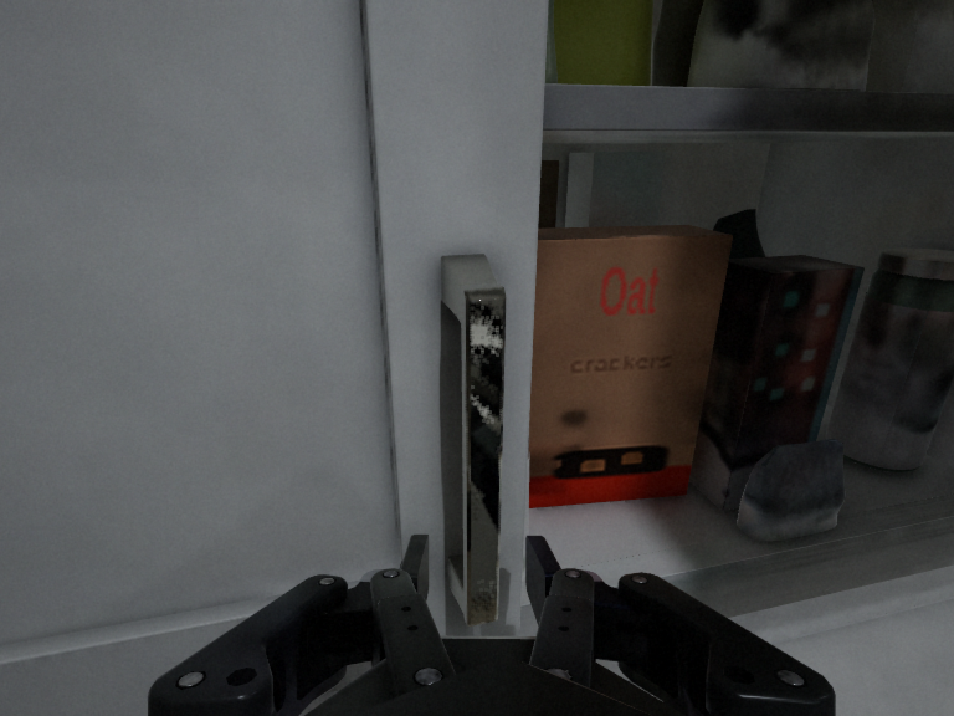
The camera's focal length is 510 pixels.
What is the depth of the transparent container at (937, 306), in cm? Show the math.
Physical size ~ 16.5 cm
Opposite edges: (867, 467), (939, 249)
Size in the image = sqrt((939 - 867)**2 + (467 - 249)**2) = 230 px
Depth = focal length * physical size / size in the image = 510 * 16.5 / 230 = 36.6 cm
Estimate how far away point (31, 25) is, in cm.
13.7
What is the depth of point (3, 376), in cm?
16.6
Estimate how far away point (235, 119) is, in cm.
15.6
